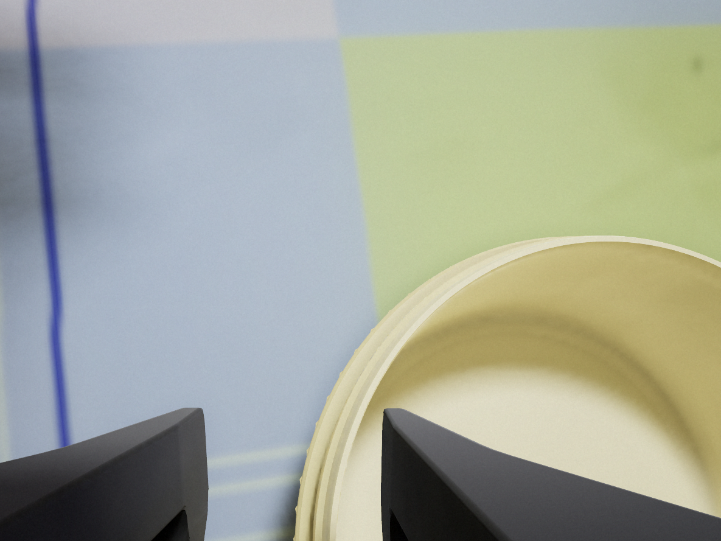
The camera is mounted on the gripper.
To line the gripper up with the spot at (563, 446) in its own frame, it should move 6.1 cm to the right and 4.7 cm down.
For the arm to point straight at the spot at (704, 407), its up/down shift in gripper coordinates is 3.8 cm down.
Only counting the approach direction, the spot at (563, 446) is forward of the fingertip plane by 8.2 cm.
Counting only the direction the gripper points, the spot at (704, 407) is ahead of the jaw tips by 8.5 cm.
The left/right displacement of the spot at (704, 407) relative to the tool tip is 9.5 cm to the right.
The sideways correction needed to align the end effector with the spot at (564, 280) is 5.6 cm to the right.
